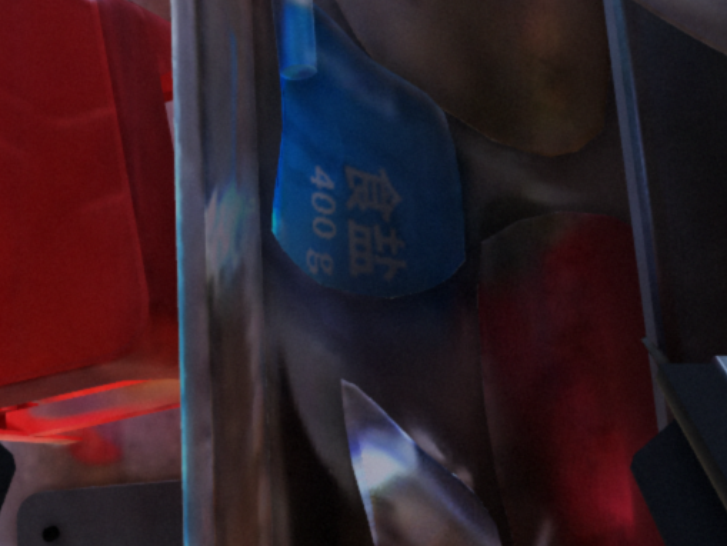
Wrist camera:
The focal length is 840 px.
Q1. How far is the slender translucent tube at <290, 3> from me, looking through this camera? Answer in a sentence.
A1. The depth at the slender translucent tube at <290, 3> is 35.1 cm.

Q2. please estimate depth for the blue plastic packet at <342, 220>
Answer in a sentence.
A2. From the lens, the blue plastic packet at <342, 220> is about 36.4 cm away.

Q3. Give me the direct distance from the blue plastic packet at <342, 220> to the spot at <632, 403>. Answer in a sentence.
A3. Between the blue plastic packet at <342, 220> and the spot at <632, 403>, the distance is 14.5 cm.

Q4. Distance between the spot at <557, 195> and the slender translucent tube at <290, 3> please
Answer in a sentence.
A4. The real-world distance between the spot at <557, 195> and the slender translucent tube at <290, 3> is approximately 15.1 cm.

